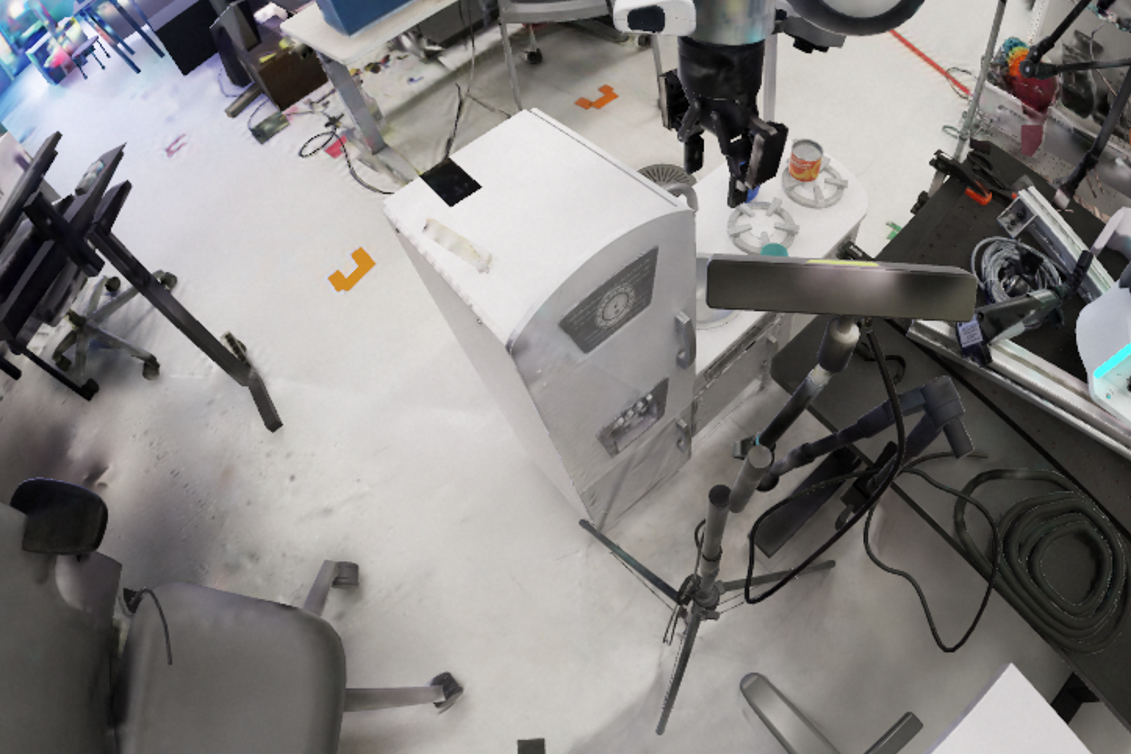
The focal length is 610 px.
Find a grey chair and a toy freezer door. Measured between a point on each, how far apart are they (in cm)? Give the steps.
Grey chair: pixel (47, 673), depth ~ 63.9 cm
Toy freezer door: pixel (657, 460), depth ~ 111.9 cm
Offset across the image ~ 109.2 cm
Depth offset = 111.9 - 63.9 = 48.0 cm
Distance = sqrt(offset across the image**2 + depth offset**2) = sqrt(109.2**2 + 48.0**2) = 119.3 cm
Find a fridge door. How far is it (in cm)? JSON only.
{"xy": [592, 319], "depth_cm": 64.1}
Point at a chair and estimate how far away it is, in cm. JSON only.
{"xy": [152, 373], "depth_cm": 181.0}
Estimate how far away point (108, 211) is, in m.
1.14
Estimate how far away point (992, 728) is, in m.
0.41
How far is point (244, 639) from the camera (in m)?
0.81
